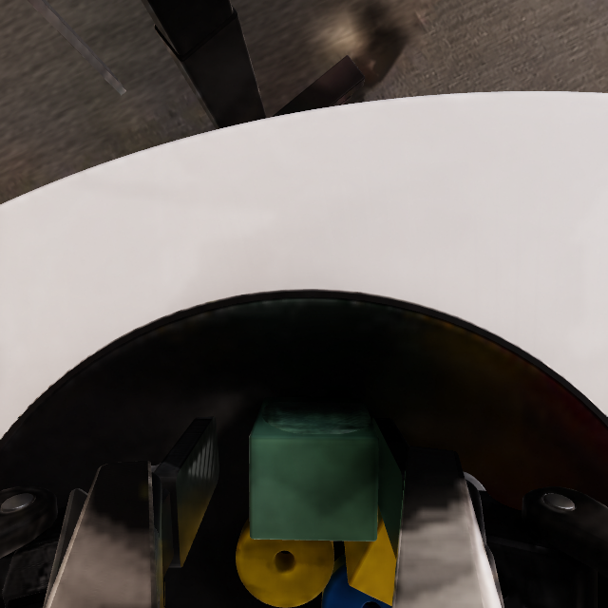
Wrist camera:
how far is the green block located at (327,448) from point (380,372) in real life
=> 3.7 cm
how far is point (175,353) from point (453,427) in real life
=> 9.6 cm
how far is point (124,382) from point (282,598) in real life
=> 9.9 cm
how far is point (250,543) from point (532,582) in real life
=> 9.9 cm
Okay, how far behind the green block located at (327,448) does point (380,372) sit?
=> 2.6 cm
